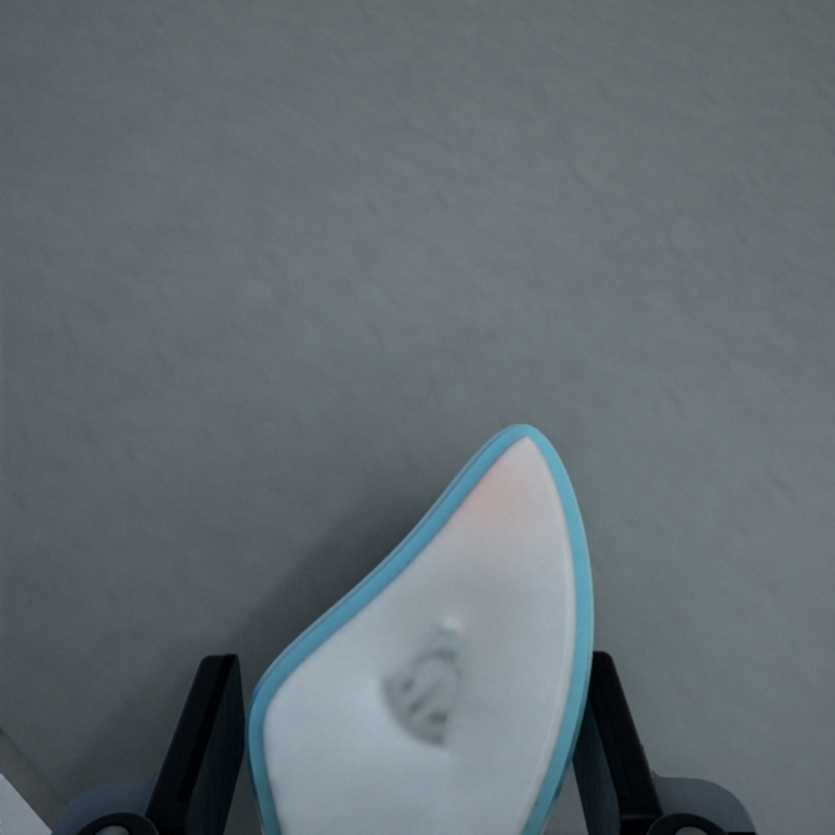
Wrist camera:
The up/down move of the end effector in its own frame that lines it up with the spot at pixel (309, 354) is 3.4 cm up.
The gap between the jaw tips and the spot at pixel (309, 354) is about 9.9 cm.
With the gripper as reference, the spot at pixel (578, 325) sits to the right.
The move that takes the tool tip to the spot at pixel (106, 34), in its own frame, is 9.5 cm to the left, 11.5 cm up and 15.8 cm forward.
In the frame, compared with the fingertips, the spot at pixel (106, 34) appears higher.
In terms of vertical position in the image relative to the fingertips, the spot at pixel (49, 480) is further up.
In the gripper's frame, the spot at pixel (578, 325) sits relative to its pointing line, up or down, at 4.0 cm up.
